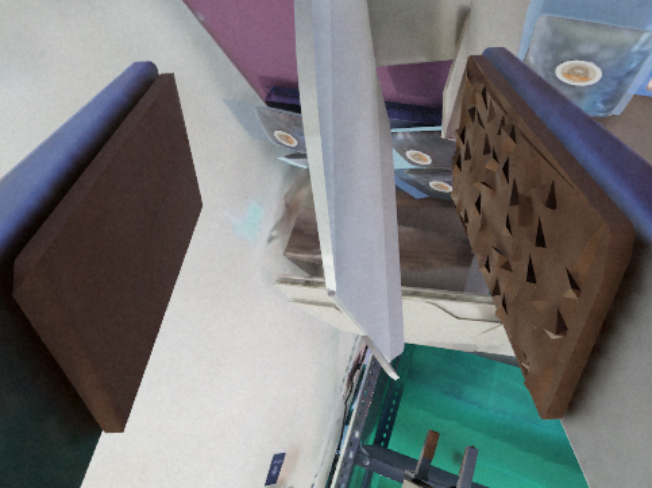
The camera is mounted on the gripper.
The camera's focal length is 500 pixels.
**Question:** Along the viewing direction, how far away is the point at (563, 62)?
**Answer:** Approximately 39.7 cm

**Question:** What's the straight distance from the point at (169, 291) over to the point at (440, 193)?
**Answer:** Approximately 73.3 cm

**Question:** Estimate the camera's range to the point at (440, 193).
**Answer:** Approximately 77.2 cm

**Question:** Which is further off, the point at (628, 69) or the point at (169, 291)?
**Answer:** The point at (628, 69)

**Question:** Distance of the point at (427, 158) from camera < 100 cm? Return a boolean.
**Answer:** True

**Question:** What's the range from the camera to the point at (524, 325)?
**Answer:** Approximately 5.8 cm

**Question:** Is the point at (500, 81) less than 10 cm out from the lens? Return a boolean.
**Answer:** True

